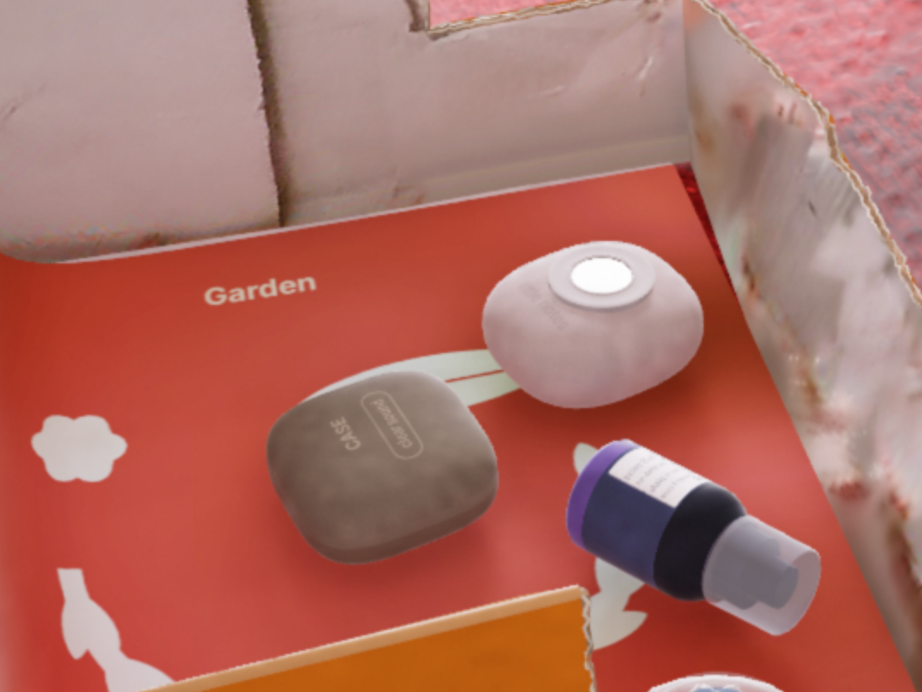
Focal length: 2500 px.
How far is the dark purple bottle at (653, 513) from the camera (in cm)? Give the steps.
Real size ≈ 2.7 cm
Edge pixels: (624, 571), (679, 464)
Apparent size = √((679 − 624)² + (571 − 464)²) = 120 px
Depth = focal length × real size / apparent size = 2500 × 2.7 / 120 = 56.2 cm
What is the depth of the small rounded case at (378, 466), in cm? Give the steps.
Real size ≈ 5.0 cm
Edge pixels: (284, 504), (479, 426)
Apparent size = √((479 − 284)² + (504 − 426)²) = 210 px
Depth = focal length × real size / apparent size = 2500 × 5.0 / 210 = 59.5 cm
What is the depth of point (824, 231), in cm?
65.4
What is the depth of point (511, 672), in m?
0.433
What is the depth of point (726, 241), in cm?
70.0
